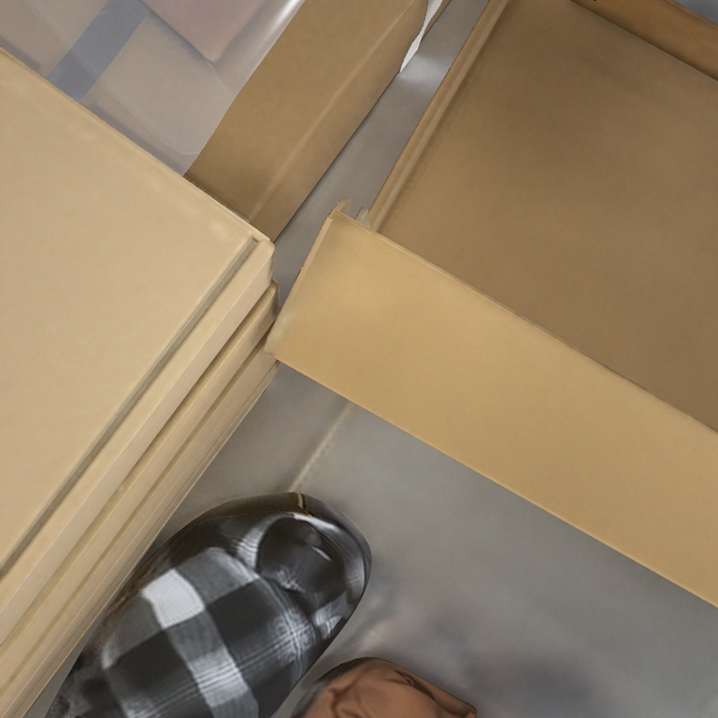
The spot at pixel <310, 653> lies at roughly 108 cm from the camera.
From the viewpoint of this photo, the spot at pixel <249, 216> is 97 cm away.
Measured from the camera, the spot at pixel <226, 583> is 106 cm away.
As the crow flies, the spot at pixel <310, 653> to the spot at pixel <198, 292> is 50 cm.
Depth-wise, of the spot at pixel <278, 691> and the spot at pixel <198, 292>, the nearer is the spot at pixel <198, 292>.
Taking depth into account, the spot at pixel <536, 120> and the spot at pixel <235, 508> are 34 cm apart.
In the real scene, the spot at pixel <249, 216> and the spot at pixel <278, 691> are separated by 30 cm, point to point.
